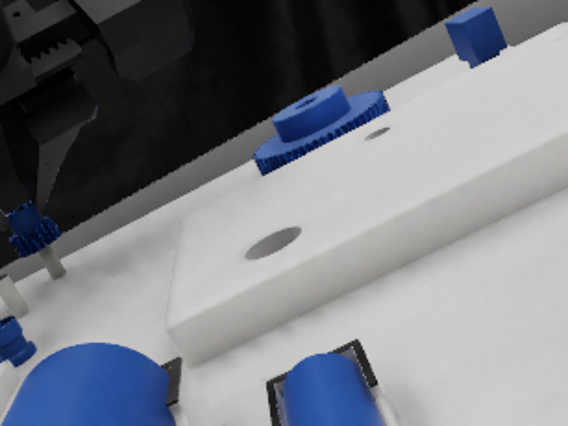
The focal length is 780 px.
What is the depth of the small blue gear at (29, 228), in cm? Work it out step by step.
Physical span ≈ 2.2 cm
Opposite edges: (17, 207), (42, 248)
Span in pixels = √((42 - 17)² + (248 - 207)²) = 48 px
Distance from the camera = focal length · physical span / span in pixels = 780 · 2.2 / 48 = 35.8 cm
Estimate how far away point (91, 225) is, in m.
0.510
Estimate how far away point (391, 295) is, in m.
0.176
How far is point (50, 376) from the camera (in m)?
0.134
